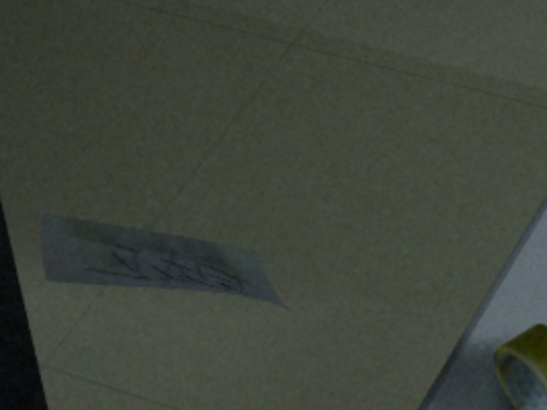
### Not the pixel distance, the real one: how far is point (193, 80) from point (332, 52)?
23 cm

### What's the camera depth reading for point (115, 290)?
361 cm

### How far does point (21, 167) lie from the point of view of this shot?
384 cm

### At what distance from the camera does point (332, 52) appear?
399 cm

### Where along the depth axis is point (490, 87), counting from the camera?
389 cm

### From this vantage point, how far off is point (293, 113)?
388 cm

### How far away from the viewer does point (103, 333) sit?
355 cm

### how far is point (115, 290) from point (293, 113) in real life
47 cm

